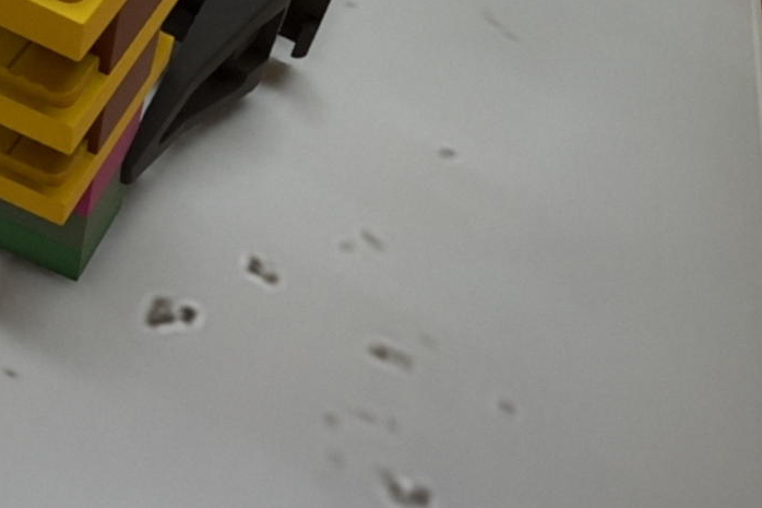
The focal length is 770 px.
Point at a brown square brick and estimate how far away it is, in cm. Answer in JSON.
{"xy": [124, 94], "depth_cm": 18.6}
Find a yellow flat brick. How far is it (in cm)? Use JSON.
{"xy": [54, 4], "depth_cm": 13.1}
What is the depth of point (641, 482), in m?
0.257
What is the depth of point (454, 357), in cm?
26.3
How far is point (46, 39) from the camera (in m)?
0.137
